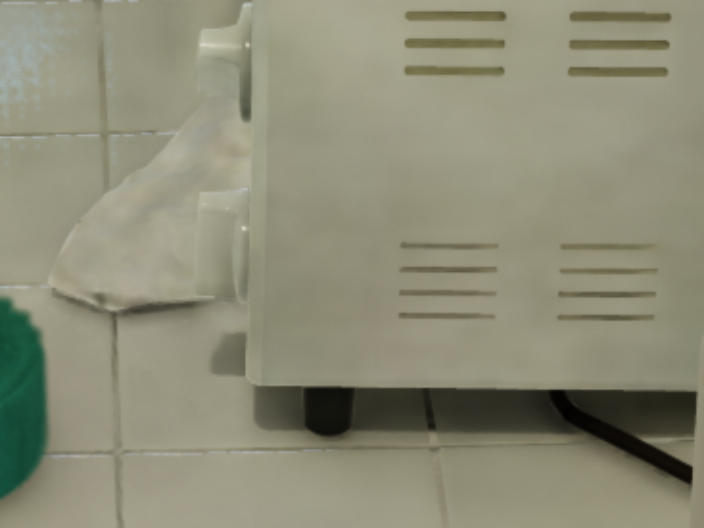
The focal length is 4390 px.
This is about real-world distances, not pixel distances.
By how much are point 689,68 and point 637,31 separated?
0.02 meters

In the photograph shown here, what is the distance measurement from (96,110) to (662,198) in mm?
335

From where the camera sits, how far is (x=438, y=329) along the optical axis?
151.8cm

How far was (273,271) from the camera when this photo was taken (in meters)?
1.50

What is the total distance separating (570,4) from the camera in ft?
4.78

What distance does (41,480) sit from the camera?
5.015 ft

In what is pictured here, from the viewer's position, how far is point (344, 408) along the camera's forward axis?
1.55 metres

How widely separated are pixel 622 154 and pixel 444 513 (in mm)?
141

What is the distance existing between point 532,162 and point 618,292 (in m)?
0.06

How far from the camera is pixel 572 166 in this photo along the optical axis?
1.48 metres

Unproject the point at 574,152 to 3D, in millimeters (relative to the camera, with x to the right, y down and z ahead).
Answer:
(75, -37, 1481)

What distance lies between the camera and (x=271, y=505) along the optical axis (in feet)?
4.98

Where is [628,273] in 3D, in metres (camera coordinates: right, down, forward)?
(0.094, 0.003, 1.504)

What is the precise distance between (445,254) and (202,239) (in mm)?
90

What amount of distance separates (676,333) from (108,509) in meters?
0.20

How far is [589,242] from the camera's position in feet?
4.92

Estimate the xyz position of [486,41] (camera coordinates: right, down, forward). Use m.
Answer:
(0.045, -0.074, 1.462)

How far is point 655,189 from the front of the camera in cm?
148.8
